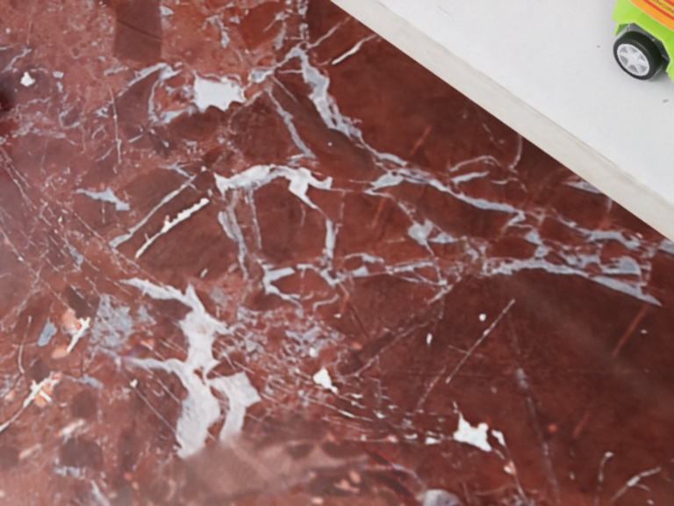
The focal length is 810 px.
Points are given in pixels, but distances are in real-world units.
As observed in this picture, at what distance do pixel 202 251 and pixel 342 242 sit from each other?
0.049m

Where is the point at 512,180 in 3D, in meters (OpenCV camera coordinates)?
(0.061, -0.025, 0.278)

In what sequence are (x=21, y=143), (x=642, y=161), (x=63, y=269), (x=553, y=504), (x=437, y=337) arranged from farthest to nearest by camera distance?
(x=21, y=143)
(x=63, y=269)
(x=437, y=337)
(x=553, y=504)
(x=642, y=161)

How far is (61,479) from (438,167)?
16.2 cm

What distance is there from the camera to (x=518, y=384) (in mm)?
251

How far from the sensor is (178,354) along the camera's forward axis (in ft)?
0.879

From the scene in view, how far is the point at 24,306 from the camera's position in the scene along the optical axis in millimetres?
281

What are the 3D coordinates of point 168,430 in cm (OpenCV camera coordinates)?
(-5.4, 5.7, 25.8)

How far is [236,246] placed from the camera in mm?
280

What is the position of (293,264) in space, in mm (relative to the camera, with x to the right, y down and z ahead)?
(-15, 4, 275)

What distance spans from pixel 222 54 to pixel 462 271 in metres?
0.128

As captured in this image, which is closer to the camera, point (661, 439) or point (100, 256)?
point (661, 439)

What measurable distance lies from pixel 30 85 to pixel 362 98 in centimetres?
13.2

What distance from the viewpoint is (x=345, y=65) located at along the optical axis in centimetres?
30.3

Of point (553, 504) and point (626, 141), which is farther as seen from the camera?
point (553, 504)

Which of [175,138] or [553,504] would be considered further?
[175,138]

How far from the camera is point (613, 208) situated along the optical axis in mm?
269

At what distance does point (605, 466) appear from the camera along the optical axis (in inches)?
9.42

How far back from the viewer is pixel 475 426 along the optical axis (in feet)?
0.814

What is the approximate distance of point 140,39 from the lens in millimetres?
319

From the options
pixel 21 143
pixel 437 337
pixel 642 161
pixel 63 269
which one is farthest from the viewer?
pixel 21 143

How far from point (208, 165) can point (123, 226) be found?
0.037 meters

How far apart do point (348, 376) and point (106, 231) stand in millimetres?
103
